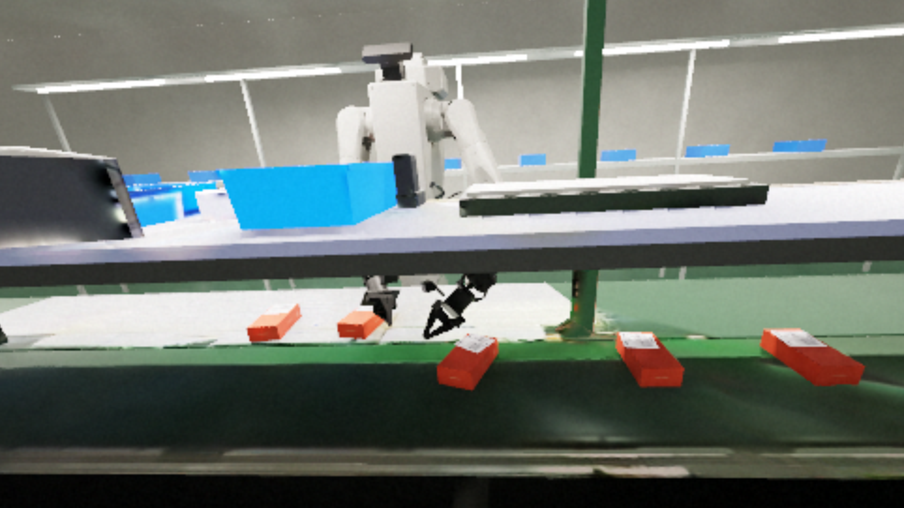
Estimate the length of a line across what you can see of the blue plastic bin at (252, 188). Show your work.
Real span ≈ 10.3 cm
Edges: (305, 165), (308, 226)
Span in the image = √((308 - 305)² + (226 - 165)²) = 61 px
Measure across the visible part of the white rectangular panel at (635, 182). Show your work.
Real span ≈ 50.1 cm
Edges: (469, 190), (746, 178)
Span in the image = √((746 - 469)² + (190 - 178)²) = 277 px
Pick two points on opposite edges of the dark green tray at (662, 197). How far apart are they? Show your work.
Real span ≈ 53.6 cm
Edges: (458, 201), (767, 197)
Span in the image = √((767 - 458)² + (201 - 197)²) = 309 px
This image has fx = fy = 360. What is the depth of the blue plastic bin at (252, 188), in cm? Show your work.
Distance from the camera = focal length · real span / span in the image = 360 · 10.3 / 61 = 60.8 cm
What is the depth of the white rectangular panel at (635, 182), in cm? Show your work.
Distance from the camera = focal length · real span / span in the image = 360 · 50.1 / 277 = 65.1 cm
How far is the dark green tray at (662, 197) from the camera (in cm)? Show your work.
Distance from the camera = focal length · real span / span in the image = 360 · 53.6 / 309 = 62.4 cm
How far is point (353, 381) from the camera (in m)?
0.900
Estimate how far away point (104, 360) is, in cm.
106.3
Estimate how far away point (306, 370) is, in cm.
96.0
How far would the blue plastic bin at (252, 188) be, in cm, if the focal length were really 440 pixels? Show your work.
Distance from the camera = focal length · real span / span in the image = 440 · 10.3 / 61 = 74.3 cm
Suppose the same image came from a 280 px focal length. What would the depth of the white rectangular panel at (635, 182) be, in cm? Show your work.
Distance from the camera = focal length · real span / span in the image = 280 · 50.1 / 277 = 50.6 cm
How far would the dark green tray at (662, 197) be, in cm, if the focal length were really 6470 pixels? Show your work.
Distance from the camera = focal length · real span / span in the image = 6470 · 53.6 / 309 = 1122.3 cm
